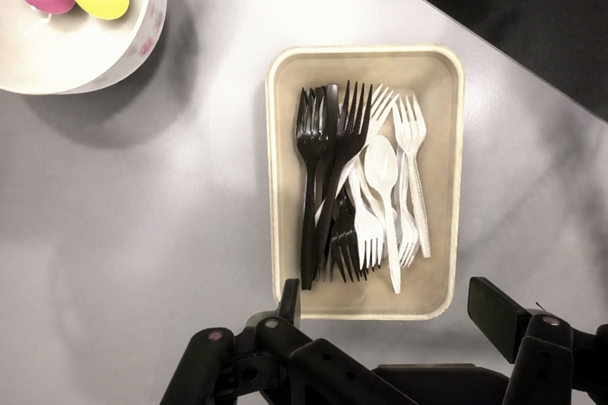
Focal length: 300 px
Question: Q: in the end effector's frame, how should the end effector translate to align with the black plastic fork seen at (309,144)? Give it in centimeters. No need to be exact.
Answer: Left by 4 cm and up by 8 cm.

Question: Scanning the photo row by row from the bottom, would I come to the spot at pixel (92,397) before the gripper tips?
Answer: Yes.

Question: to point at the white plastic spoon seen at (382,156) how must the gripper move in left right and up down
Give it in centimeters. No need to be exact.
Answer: Right by 2 cm and up by 6 cm.

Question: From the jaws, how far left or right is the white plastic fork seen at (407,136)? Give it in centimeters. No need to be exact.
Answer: Right by 4 cm.

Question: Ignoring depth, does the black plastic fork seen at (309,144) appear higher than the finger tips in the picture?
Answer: Yes.

